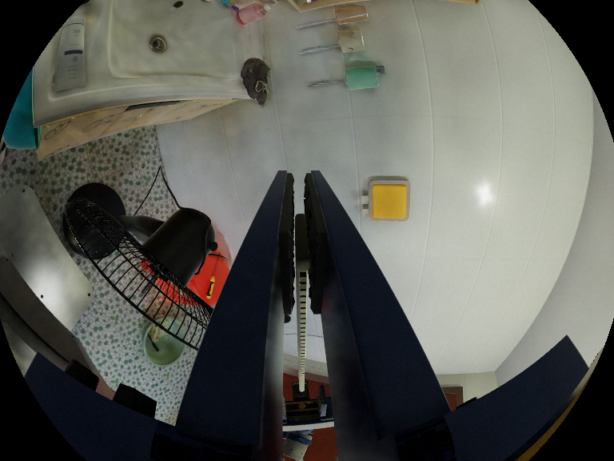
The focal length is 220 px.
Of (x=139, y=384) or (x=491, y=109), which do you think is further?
(x=139, y=384)

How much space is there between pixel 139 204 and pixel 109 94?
3.307 ft

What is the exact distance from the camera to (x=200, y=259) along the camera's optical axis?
390mm

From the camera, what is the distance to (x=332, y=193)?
0.206 feet

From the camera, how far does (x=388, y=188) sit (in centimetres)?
77.6

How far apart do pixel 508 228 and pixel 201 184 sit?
1.56m

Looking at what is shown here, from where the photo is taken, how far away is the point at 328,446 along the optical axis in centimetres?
92.3

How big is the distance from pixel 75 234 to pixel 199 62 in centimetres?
73.5

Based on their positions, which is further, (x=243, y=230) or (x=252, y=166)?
(x=243, y=230)

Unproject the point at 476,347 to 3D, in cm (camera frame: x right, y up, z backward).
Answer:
(113.7, -78.8, -102.1)

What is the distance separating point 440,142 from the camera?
2.161 feet

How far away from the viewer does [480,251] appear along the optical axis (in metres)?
0.77

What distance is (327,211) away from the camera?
51mm

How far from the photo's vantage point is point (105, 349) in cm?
73.1

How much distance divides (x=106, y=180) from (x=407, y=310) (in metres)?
1.78

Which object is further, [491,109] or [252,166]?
[252,166]

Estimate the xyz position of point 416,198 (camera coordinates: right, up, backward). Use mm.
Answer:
(435, 125, -791)

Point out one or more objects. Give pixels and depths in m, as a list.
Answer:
- beige-grey cylinder (348, 38): 0.523 m
- dark brown cloth (254, 66): 0.629 m
- pale green basin (172, 346): 1.173 m
- copper-brown cylinder (357, 16): 0.486 m
- comb (303, 245): 0.064 m
- sink cabinet door (105, 120): 0.386 m
